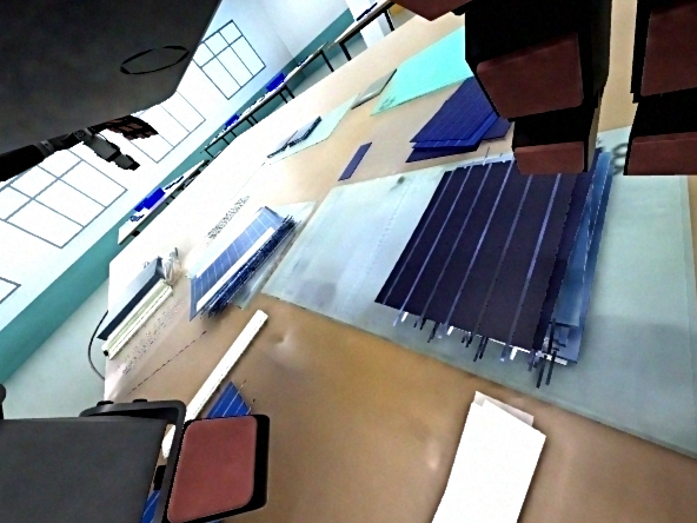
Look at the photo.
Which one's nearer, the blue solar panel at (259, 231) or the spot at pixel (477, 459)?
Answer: Looks like the spot at pixel (477, 459).
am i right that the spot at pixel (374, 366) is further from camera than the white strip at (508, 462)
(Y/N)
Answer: Y
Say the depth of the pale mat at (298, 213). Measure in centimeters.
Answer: Around 48.6 cm.
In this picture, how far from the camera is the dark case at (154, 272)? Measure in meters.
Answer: About 0.767 m from the camera.
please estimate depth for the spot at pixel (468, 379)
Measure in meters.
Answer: Approximately 0.165 m.
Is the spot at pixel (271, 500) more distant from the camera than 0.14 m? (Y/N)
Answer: Y
